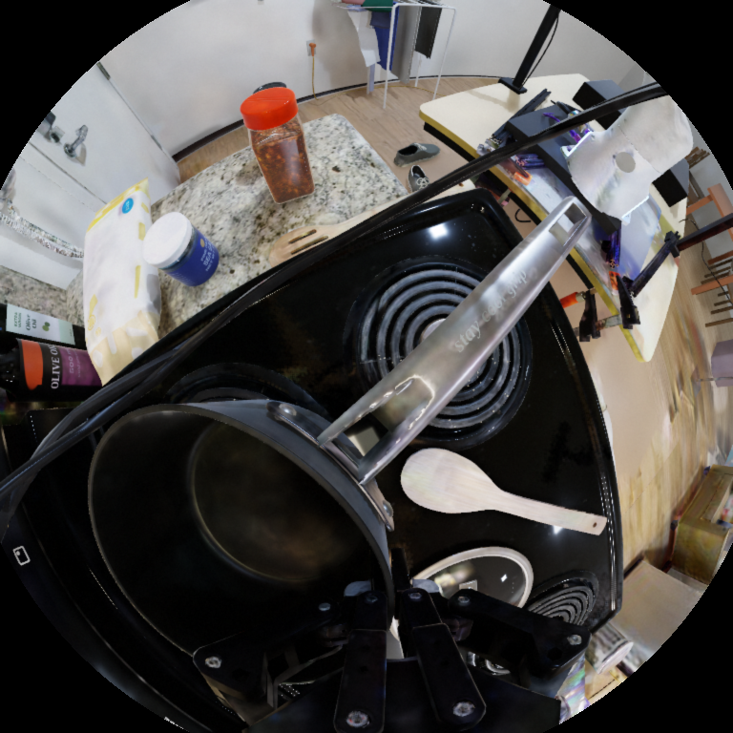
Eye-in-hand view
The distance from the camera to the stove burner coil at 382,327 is 24 cm.
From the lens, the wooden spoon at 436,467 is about 23 cm away.
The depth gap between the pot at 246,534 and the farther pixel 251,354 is 5 cm.
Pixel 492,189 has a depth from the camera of 42 cm.
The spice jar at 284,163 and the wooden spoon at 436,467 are 35 cm apart.
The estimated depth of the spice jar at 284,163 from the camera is 24 cm.
